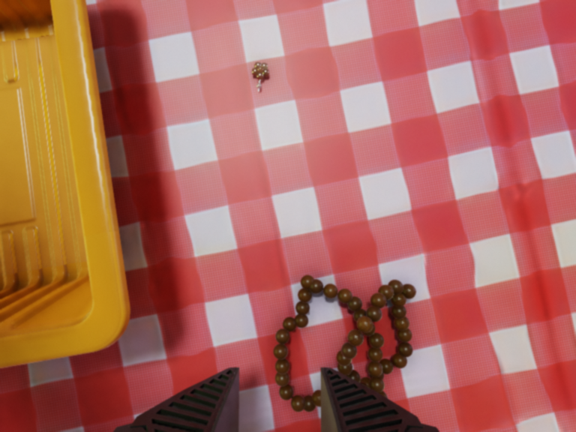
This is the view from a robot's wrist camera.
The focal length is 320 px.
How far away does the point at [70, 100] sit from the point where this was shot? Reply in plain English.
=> The point at [70, 100] has a depth from the camera of 12.2 cm.
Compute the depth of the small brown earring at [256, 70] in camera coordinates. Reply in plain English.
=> The distance from the camera to the small brown earring at [256, 70] is 18.4 cm.
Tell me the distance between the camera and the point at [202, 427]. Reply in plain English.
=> The estimated depth of the point at [202, 427] from the camera is 9.3 cm.
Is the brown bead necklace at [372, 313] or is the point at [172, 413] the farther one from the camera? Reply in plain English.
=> Depth comparison of the brown bead necklace at [372, 313] and the point at [172, 413]: the farther is the brown bead necklace at [372, 313].
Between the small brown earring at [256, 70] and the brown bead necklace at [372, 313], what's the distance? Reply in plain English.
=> The small brown earring at [256, 70] and the brown bead necklace at [372, 313] are 14.8 cm apart.
